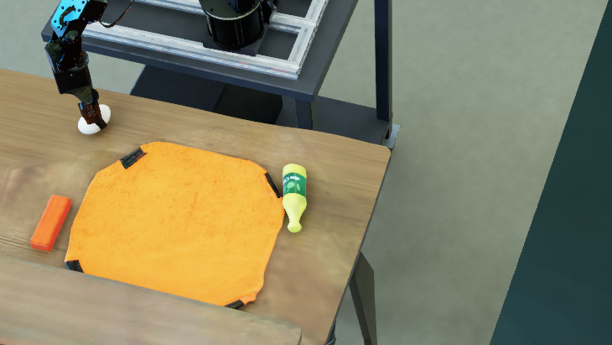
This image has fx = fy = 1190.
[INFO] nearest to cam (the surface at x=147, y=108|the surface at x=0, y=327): surface at x=0, y=327
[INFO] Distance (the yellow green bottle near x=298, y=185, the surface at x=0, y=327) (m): 0.5
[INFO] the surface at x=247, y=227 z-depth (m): 1.7
